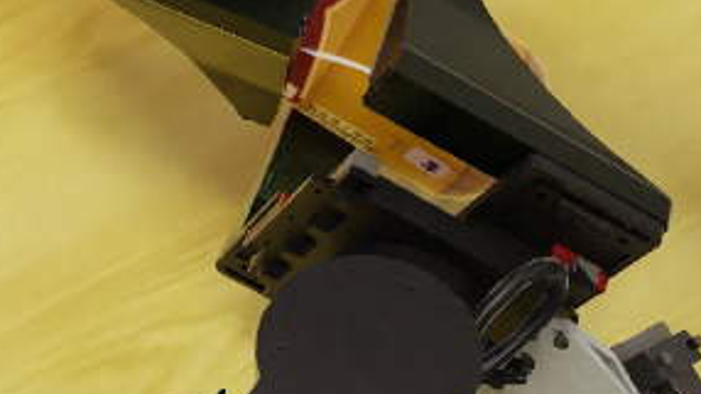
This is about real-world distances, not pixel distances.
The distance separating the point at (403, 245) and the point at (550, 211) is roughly 5 cm.
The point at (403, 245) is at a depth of 49 cm.
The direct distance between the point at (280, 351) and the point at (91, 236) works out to 30 cm.
